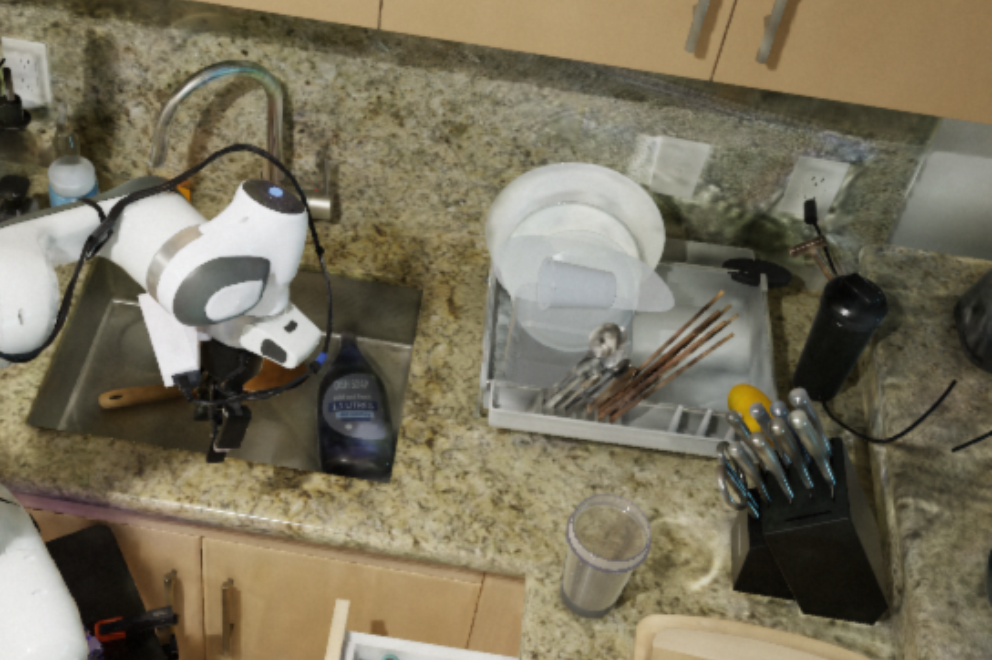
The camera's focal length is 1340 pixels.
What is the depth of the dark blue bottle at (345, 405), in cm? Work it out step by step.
Real span: about 11.2 cm
Edges: (317, 407), (389, 403)
Apparent span = sqrt((389 - 317)^2 + (407 - 403)^2) = 72 px
Depth = focal length * real span / apparent span = 1340 * 11.2 / 72 = 208.4 cm
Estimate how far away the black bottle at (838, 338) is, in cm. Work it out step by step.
Real span: about 8.0 cm
Edges: (811, 323), (862, 352)
Apparent span = sqrt((862 - 811)^2 + (352 - 323)^2) = 59 px
Depth = focal length * real span / apparent span = 1340 * 8.0 / 59 = 181.7 cm
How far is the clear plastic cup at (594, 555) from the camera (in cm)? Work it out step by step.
Real span: about 9.4 cm
Edges: (567, 553), (643, 560)
Apparent span = sqrt((643 - 567)^2 + (560 - 553)^2) = 76 px
Depth = focal length * real span / apparent span = 1340 * 9.4 / 76 = 165.7 cm
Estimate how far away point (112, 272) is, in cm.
219.5
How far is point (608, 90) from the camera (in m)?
1.964
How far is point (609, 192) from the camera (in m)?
1.929
